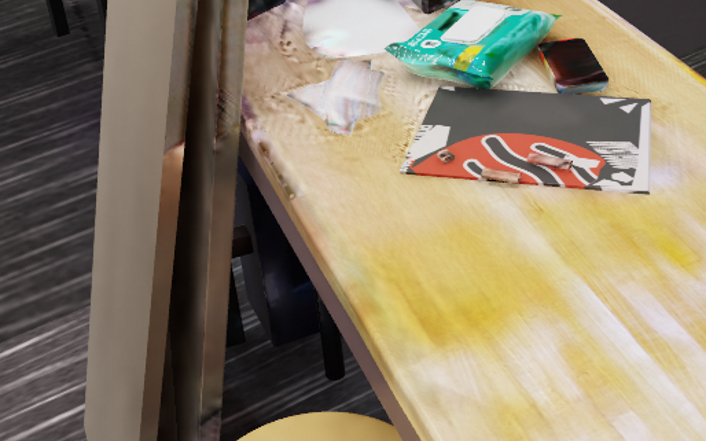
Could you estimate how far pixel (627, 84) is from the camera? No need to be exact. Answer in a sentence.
Its depth is about 1.6 m.

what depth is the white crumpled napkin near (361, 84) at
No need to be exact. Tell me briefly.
1.7 m from the camera.

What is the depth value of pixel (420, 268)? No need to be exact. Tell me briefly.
Roughly 1.3 m from the viewpoint.

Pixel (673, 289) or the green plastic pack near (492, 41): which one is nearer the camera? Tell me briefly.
Going with pixel (673, 289).

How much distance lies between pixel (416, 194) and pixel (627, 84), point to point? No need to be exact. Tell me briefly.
About 0.4 m, straight-line.

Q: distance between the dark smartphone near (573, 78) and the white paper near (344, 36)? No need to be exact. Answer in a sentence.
My estimate is 0.4 m.

